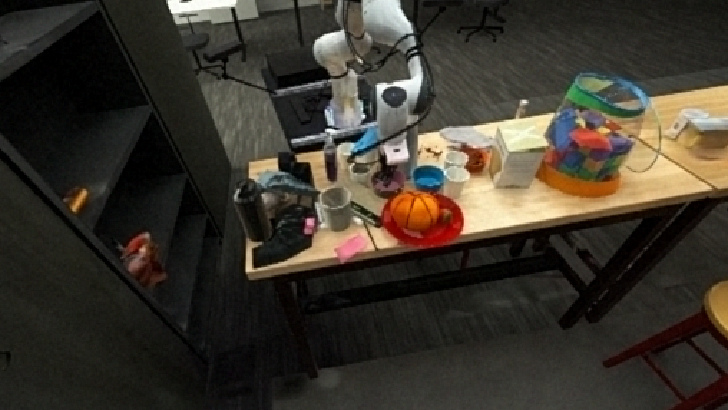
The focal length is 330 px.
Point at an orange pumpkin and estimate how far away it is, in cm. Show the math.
Location: (424, 210)
Edge pixels: (390, 211), (438, 211)
Size in pixels = 438 − 390 = 48 px
Real size ≈ 14.3 cm
Distance from the camera = focal length × real size / size in pixels = 330 × 14.3 / 48 = 98.3 cm
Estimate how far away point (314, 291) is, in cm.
207.7
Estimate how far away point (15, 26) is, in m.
1.132
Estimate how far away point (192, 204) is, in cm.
212.5
